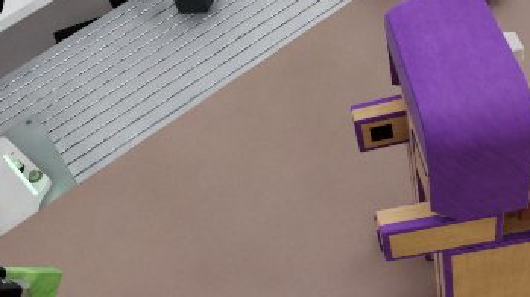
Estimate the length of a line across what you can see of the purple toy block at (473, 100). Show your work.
Actual size ~ 5.3 cm
Opposite edges: (412, 119), (528, 84)
Apparent size = sqrt((528 - 412)**2 + (119 - 84)**2) = 121 px
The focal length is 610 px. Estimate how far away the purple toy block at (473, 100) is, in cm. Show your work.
Distance from the camera = focal length * actual size / apparent size = 610 * 5.3 / 121 = 26.7 cm
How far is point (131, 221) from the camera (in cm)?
59.9
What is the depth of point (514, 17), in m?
0.625
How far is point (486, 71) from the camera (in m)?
0.274
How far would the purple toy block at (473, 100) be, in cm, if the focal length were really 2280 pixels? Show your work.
Distance from the camera = focal length * actual size / apparent size = 2280 * 5.3 / 121 = 99.9 cm
